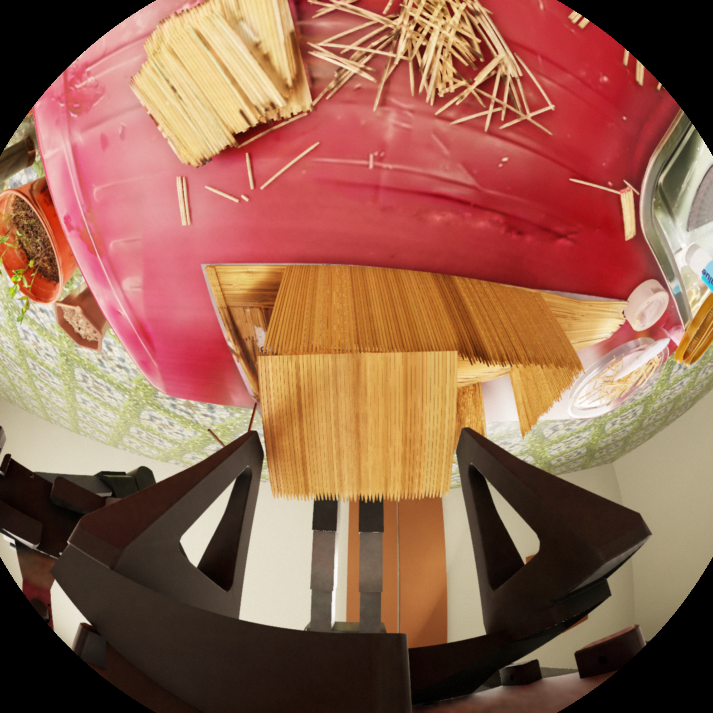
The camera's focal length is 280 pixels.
How far is pixel (585, 332) from me, looking through this camera, in inches?
Answer: 7.0 inches
Say the depth of the light brown wooden panel near (372, 432). I need it in inches.
Answer: 4.2 inches
Not the pixel distance, the real one: how far is the light brown wooden panel near (372, 432) from pixel (458, 382), in inches?
Answer: 5.9 inches
What is the depth value of pixel (343, 469), in inches?
Answer: 4.3 inches
What distance separates pixel (458, 382) from the camera, in inches?
Answer: 9.1 inches
Pixel (163, 537) — depth, in inches?
Answer: 1.7 inches
Need depth of pixel (245, 512) from the camera. I need it in inches.
Answer: 3.4 inches
Say the depth of pixel (231, 465). I need it in inches.
Answer: 3.1 inches
